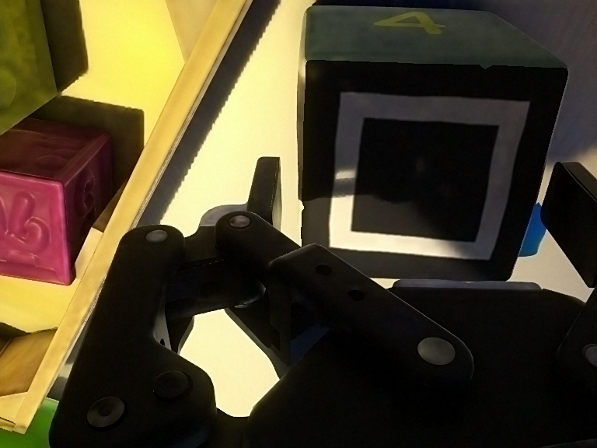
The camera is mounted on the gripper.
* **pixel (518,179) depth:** 15.7 cm
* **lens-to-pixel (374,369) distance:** 8.3 cm
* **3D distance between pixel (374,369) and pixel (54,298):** 26.6 cm
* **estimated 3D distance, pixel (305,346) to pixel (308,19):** 12.8 cm
